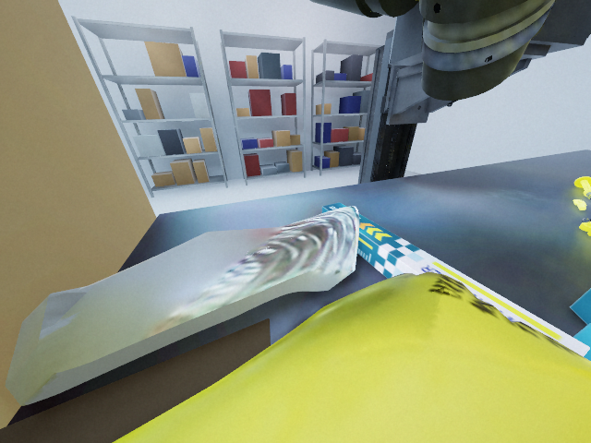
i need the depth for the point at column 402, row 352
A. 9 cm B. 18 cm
A.
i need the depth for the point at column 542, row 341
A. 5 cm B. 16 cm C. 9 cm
C.
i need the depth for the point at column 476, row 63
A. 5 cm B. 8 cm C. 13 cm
C.
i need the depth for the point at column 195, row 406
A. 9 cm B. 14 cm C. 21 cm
A.
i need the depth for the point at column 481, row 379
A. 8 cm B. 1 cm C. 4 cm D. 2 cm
A.
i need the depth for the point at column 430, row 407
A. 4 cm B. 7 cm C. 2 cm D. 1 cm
B.
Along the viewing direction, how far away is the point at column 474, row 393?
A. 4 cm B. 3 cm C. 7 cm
C.
